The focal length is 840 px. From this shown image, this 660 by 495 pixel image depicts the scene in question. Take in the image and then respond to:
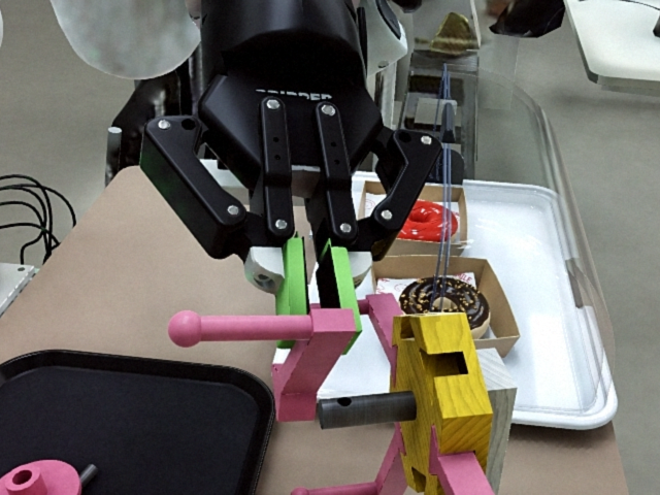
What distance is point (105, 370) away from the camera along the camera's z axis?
0.780 meters

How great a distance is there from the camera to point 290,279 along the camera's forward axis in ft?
1.057

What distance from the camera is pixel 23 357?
2.557 ft

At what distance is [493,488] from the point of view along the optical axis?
0.415 m

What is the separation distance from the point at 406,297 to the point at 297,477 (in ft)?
0.773

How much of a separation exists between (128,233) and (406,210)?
71.4 centimetres

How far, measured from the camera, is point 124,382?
76.9cm

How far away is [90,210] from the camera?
41.66 inches

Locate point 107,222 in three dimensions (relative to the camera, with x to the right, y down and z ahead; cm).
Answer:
(-27.3, -3.1, 103.4)

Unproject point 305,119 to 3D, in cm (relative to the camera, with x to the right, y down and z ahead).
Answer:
(-1.1, -5.6, 36.5)

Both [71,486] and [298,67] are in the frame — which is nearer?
[298,67]

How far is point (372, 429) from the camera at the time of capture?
0.730 m

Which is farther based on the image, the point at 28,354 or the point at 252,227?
the point at 28,354

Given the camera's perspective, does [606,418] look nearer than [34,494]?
No

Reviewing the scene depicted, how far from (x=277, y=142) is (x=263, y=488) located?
39.9 cm

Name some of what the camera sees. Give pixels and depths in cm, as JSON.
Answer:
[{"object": "pink rod", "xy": [316, 353], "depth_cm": 31.8}, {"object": "pink bar", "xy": [466, 482], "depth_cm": 34.4}, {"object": "stand", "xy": [455, 399], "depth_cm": 35.5}]

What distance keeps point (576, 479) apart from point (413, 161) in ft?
1.398

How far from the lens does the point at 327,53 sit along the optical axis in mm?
368
